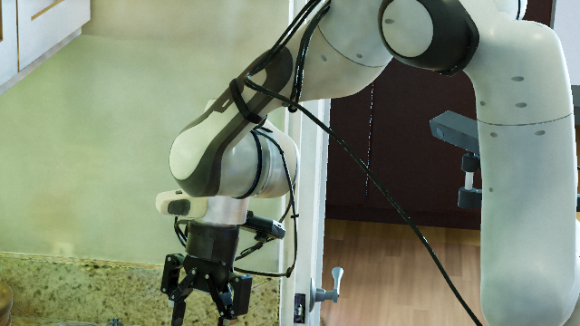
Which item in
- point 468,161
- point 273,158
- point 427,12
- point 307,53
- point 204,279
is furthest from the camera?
point 468,161

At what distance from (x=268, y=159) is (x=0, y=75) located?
0.376m

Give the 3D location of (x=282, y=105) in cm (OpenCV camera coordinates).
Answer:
(-1.0, -7.2, 161.1)

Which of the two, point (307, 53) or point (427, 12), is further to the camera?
point (307, 53)

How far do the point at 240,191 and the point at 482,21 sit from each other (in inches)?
17.41

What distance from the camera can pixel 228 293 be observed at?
185.1 centimetres

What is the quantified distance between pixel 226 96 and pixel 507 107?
39.2 cm

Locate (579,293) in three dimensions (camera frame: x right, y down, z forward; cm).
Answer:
(34.4, 15.5, 152.6)

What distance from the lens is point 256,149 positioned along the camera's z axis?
1.709 metres

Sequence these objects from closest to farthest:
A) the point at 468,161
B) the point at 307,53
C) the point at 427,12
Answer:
the point at 427,12 → the point at 307,53 → the point at 468,161

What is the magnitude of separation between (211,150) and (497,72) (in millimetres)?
409

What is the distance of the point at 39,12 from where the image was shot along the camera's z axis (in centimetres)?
171.5

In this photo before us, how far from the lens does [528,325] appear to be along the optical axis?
142.2 cm

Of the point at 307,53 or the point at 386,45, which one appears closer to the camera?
the point at 386,45

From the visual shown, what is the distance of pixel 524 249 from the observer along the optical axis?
1.437 m

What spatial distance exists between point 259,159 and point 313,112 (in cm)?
41.9

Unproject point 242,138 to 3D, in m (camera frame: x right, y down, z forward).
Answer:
(-0.061, -0.032, 1.653)

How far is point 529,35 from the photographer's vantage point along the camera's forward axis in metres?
1.429

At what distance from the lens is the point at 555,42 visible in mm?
1441

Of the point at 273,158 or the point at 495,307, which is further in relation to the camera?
the point at 273,158

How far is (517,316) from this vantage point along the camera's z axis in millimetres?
1420

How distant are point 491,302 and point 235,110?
0.420 meters

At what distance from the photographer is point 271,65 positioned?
159.8cm
